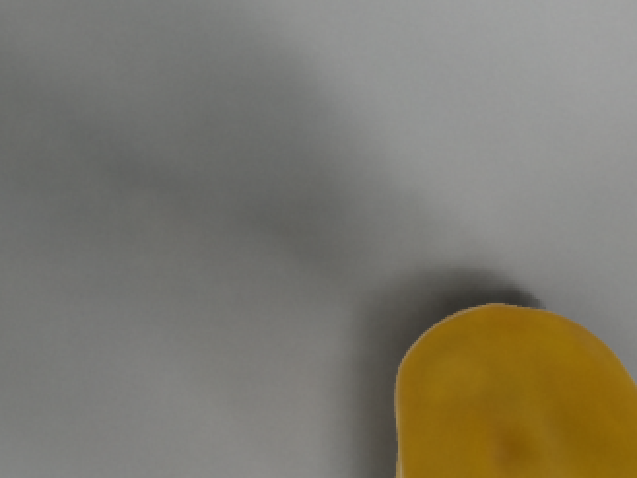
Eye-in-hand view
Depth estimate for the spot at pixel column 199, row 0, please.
about 5.7 inches
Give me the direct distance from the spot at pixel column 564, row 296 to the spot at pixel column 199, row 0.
about 4.6 inches
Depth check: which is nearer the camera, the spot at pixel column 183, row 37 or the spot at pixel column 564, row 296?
the spot at pixel column 183, row 37
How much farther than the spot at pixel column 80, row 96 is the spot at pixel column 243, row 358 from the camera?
about 1.1 inches
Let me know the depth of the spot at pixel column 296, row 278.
about 6.8 inches
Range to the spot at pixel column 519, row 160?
about 6.3 inches
